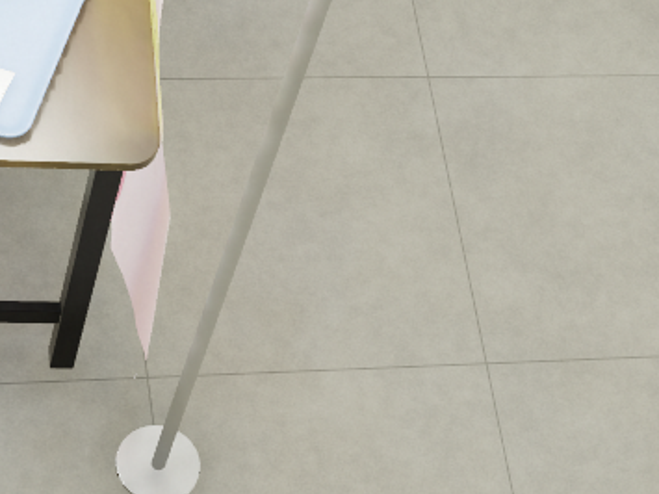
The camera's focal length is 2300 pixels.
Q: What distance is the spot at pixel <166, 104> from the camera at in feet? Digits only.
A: 13.6
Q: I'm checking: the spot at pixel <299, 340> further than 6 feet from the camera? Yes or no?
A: yes
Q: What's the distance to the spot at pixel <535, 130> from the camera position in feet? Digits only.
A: 14.1
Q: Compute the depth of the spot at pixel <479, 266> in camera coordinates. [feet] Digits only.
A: 13.5
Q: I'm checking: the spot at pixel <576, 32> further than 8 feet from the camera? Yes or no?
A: yes
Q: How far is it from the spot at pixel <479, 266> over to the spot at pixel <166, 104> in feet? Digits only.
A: 2.1
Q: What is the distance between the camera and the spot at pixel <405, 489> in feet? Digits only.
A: 12.7
